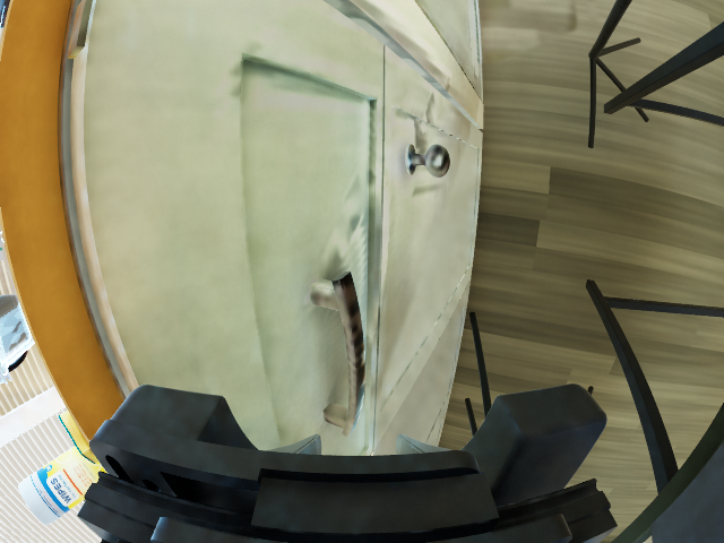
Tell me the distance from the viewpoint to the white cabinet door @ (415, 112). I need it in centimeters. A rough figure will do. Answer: 27 centimetres.
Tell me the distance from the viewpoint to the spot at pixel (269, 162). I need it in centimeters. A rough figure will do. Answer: 13 centimetres.
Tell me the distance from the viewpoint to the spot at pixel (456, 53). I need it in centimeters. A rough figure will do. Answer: 38 centimetres.
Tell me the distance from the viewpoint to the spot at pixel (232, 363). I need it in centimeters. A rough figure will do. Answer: 12 centimetres.
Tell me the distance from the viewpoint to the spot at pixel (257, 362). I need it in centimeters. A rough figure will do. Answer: 13 centimetres.
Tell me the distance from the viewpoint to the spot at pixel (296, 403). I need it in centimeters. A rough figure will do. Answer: 18 centimetres.
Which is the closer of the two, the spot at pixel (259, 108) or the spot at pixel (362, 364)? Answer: The spot at pixel (259, 108).
